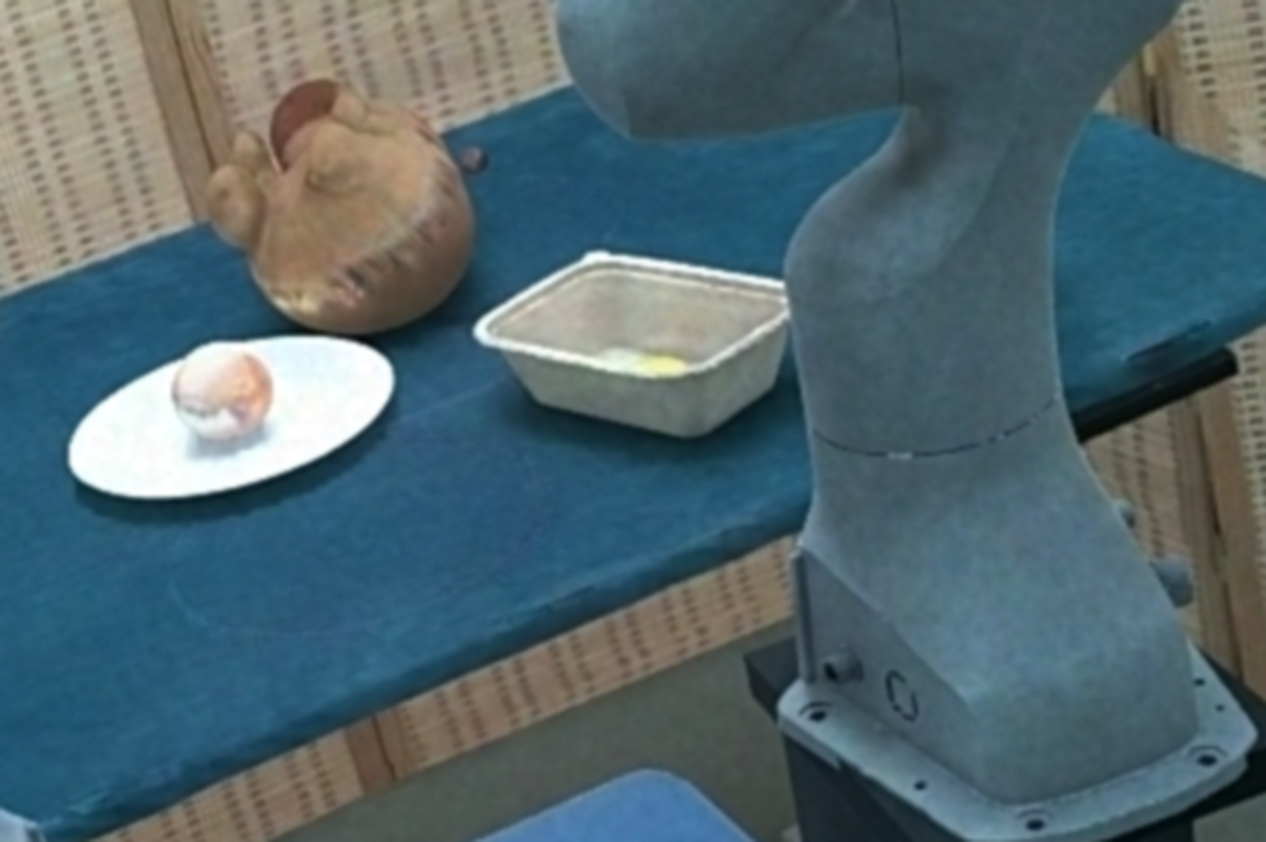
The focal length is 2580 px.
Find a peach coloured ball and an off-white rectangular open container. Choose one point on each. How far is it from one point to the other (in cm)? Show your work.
Peach coloured ball: pixel (233, 378), depth ~ 158.3 cm
Off-white rectangular open container: pixel (617, 309), depth ~ 160.2 cm
Gap in the image plane ~ 24.1 cm
Depth gap = 160.2 - 158.3 = 1.9 cm
Distance = sqrt(gap in the image plane**2 + depth gap**2) = sqrt(24.1**2 + 1.9**2) = 24.2 cm
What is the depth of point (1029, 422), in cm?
109.0
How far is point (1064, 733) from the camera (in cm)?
106.6
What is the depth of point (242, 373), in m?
1.586
